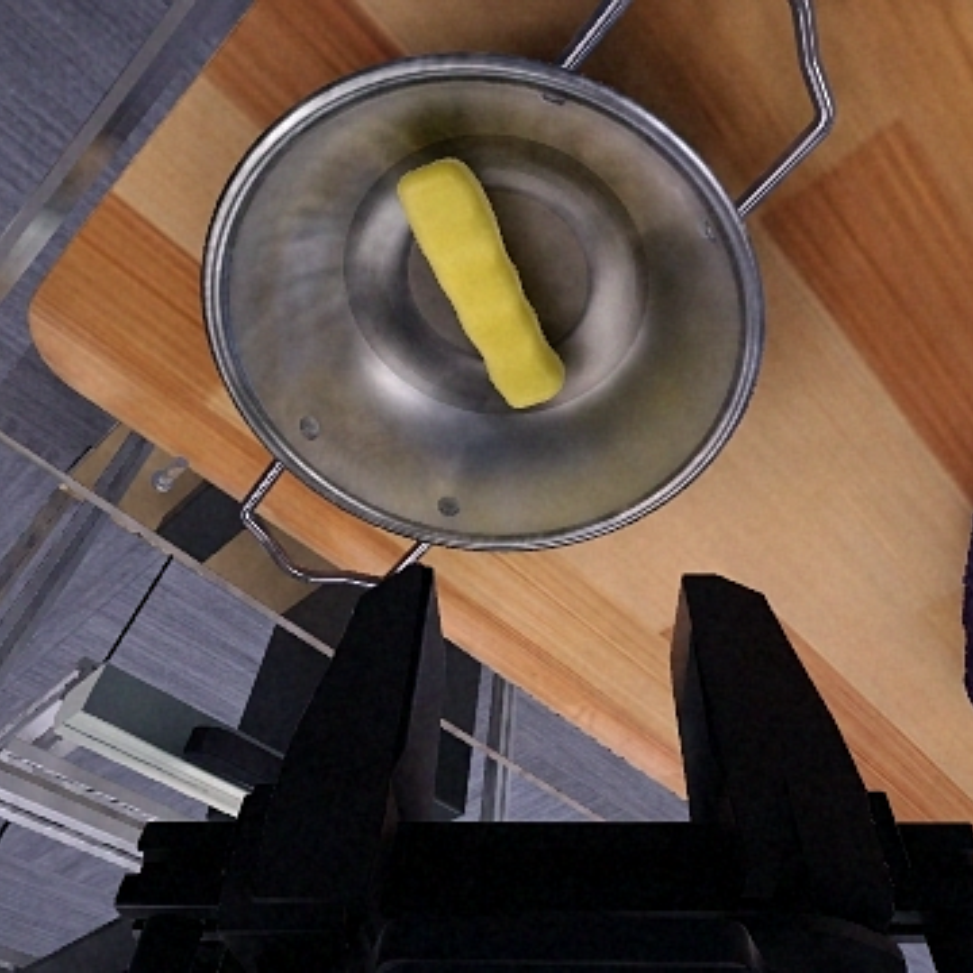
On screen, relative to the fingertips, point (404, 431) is higher.
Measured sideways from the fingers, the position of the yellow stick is 2.1 centimeters to the left.
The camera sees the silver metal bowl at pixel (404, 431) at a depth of 18.6 centimeters.
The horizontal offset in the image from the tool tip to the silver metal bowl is 3.5 centimeters to the left.
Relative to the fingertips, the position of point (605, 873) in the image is lower.
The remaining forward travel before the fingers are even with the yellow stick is 5.7 centimeters.
